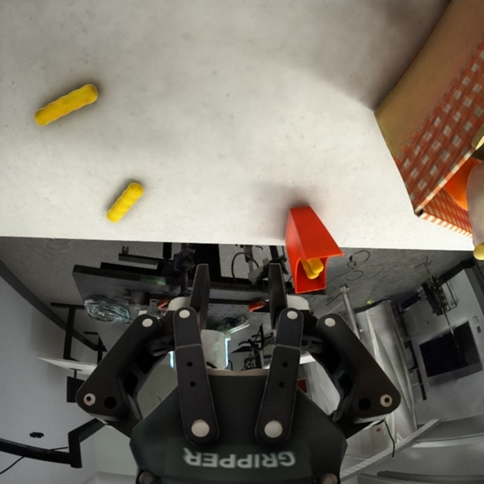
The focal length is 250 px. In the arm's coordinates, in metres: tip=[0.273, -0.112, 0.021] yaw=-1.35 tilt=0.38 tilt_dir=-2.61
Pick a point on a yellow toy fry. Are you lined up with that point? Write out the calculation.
Yellow toy fry: at (77, 101)
Spot straight below the gripper: (227, 182)
Gap right in the image ≈ -0.096 m
Gap up in the image ≈ 0.101 m
Image right, in the arm's axes = (cos(yaw), sin(yaw)) = (cos(-1.35), sin(-1.35)) = (0.219, -0.976)
Image up, in the arm's axes = (-sin(yaw), cos(yaw)) = (0.976, 0.219)
Move = gap right × image right + gap up × image up = -0.096 × (0.219, -0.976) + 0.101 × (0.976, 0.219) = (0.078, 0.116) m
Goal = tip + move = (0.273, -0.112) + (0.078, 0.116) = (0.351, 0.004) m
Length of the move = √(0.078² + 0.116²) = 0.140 m
Lined up (within 0.02 m)? 0.140 ≥ 0.02, so no
